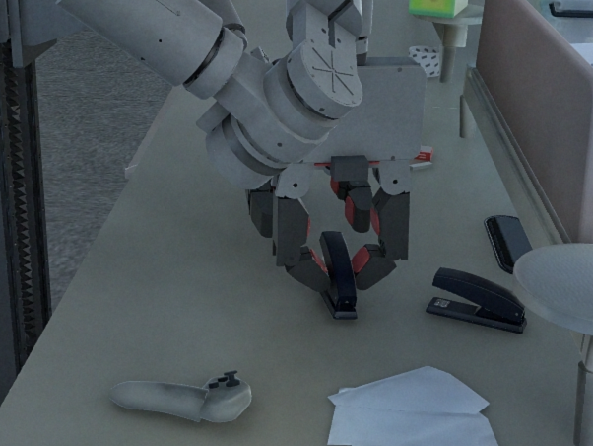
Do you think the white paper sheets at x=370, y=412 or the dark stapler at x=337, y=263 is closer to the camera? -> The white paper sheets sits closer.
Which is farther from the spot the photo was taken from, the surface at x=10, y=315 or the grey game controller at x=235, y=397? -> The surface at x=10, y=315 is the farther one.
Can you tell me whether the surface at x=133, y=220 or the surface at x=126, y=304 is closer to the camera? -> Should be the surface at x=126, y=304.
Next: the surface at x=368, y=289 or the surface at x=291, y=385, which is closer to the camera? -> Going with the surface at x=291, y=385.
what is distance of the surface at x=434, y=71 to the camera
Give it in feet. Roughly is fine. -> Close to 8 feet.
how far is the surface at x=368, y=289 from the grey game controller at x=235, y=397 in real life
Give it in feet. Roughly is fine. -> Straight line: 1 foot.
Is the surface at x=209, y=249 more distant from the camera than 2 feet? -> yes
